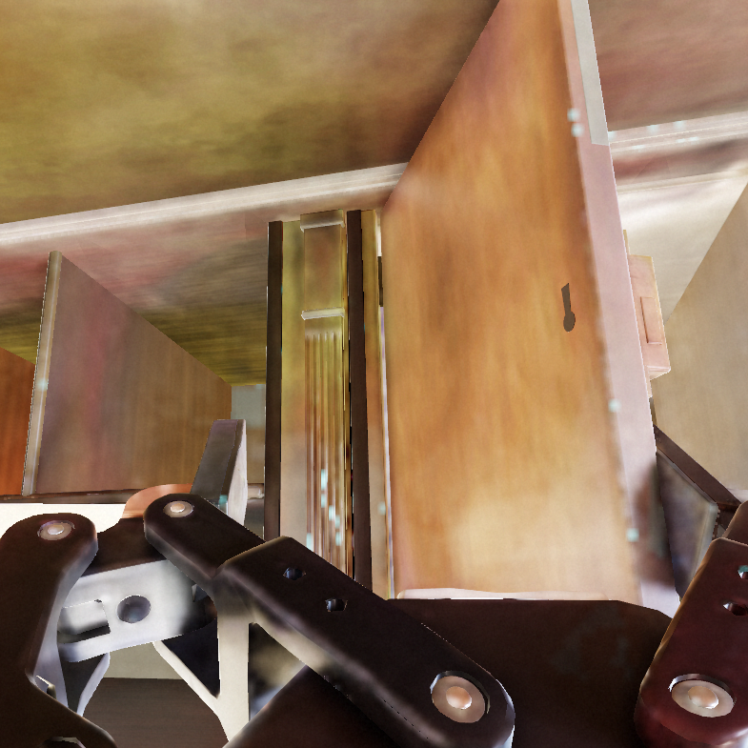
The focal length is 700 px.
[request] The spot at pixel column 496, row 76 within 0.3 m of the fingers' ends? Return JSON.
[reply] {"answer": true}
